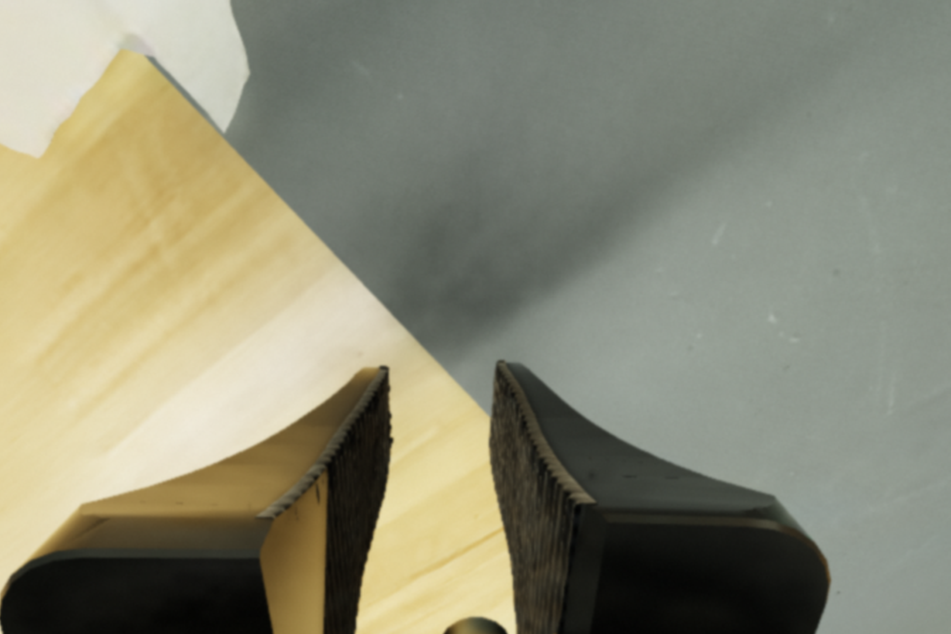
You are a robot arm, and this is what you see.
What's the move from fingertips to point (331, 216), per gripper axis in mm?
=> left by 28 mm, then up by 40 mm, then forward by 28 mm
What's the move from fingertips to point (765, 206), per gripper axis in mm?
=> right by 84 mm, then up by 42 mm, then forward by 31 mm
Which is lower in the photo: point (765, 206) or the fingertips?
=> the fingertips
